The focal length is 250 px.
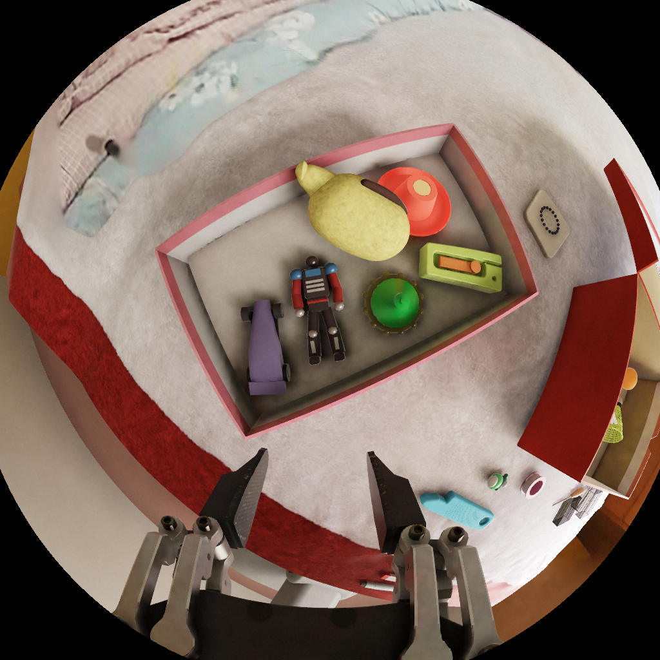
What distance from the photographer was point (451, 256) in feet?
0.566

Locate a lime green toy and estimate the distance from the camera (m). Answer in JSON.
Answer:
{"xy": [450, 266], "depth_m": 0.169}

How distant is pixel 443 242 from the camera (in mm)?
183

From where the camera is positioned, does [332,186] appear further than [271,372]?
No

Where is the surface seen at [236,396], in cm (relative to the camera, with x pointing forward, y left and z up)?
(18.4, 7.5, -5.3)

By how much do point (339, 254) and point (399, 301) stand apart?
2.47 inches

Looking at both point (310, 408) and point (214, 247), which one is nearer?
point (310, 408)

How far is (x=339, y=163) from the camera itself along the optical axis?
6.25 inches

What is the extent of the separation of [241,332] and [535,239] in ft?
1.154

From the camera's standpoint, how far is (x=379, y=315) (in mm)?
176

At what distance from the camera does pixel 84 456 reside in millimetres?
804

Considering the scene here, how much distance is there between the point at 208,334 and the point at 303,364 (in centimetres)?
8.4

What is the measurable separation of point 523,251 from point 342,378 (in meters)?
0.179

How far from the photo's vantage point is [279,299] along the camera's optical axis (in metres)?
0.190

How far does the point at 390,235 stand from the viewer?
13.9 cm

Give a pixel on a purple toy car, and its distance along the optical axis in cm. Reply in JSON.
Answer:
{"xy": [274, 376], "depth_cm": 17.6}

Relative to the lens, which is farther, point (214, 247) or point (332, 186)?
point (214, 247)

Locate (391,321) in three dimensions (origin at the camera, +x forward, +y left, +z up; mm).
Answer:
(175, -44, 6)

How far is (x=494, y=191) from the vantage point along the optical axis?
142 millimetres
